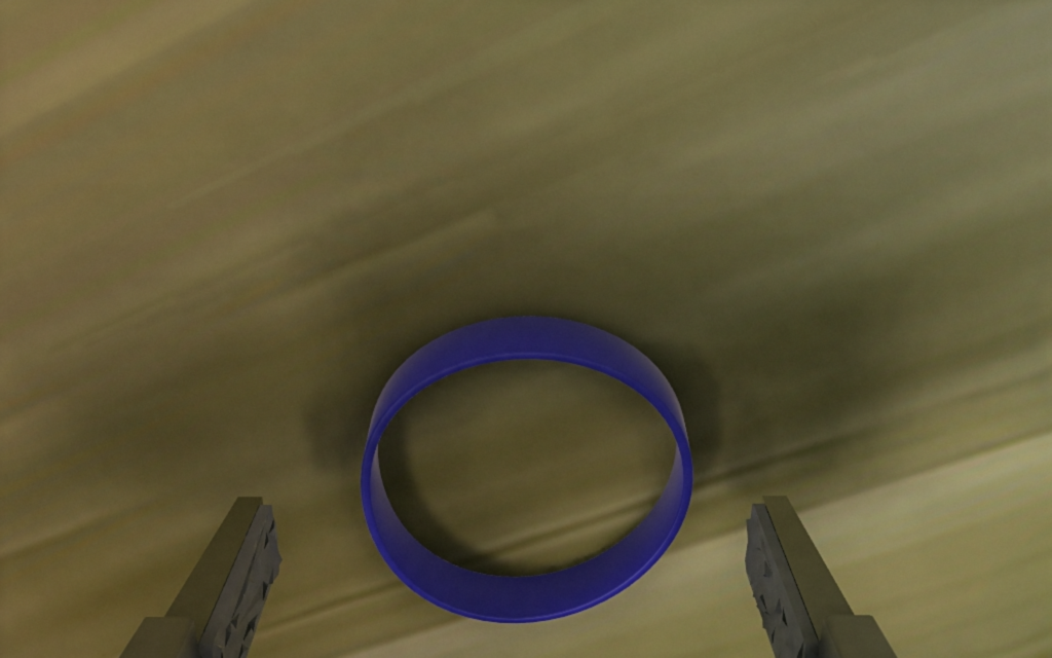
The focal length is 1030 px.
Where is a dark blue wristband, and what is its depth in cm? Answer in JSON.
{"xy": [636, 552], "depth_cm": 20.8}
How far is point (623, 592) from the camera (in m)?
0.226
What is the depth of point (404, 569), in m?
0.206
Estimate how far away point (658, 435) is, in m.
0.202
